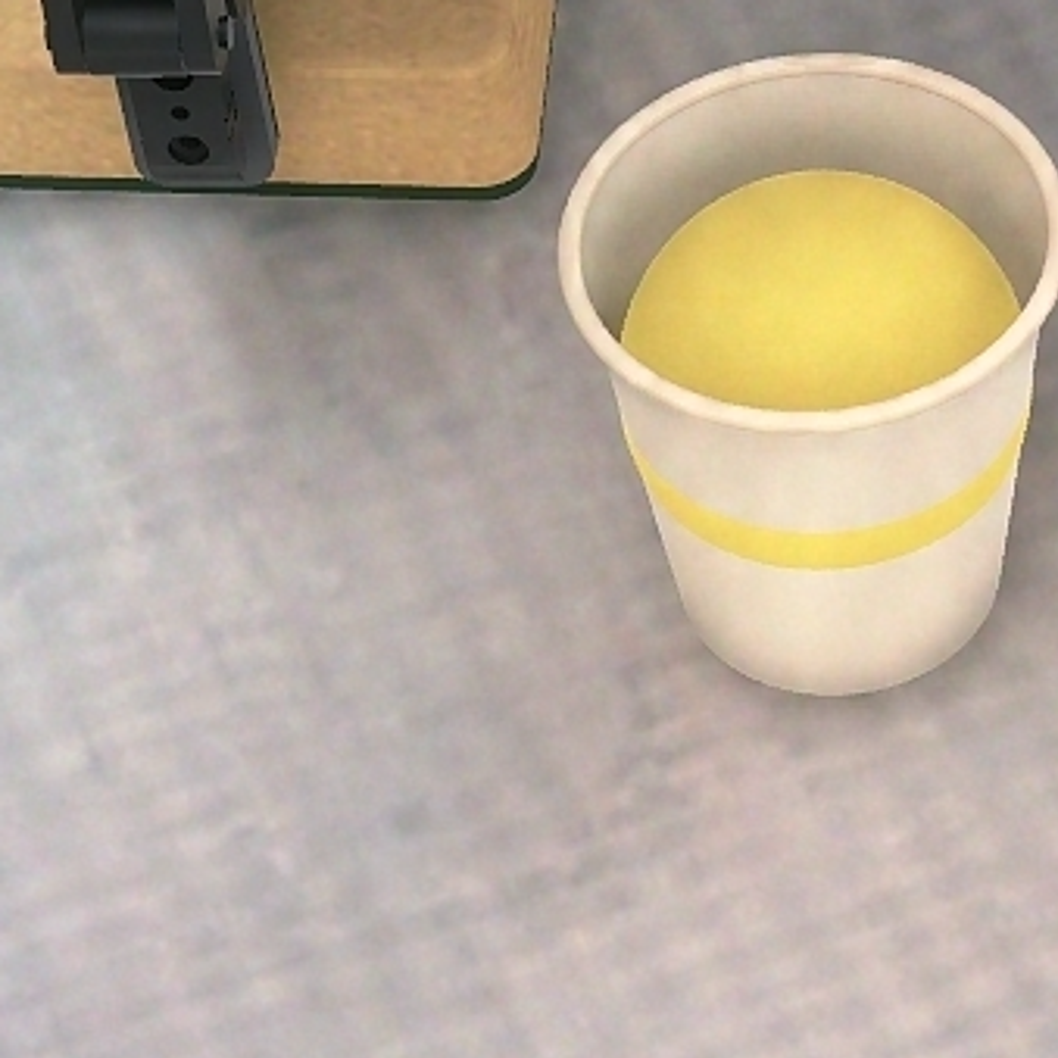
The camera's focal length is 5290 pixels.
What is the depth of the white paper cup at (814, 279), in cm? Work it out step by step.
Physical size ≈ 7.2 cm
Opposite edges: (814, 53), (814, 533)
Size in the image = 533 - 53 = 480 px
Depth = focal length * physical size / size in the image = 5290 * 7.2 / 480 = 79.3 cm
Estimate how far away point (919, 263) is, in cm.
74.8
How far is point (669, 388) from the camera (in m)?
0.727
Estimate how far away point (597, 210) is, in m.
0.756
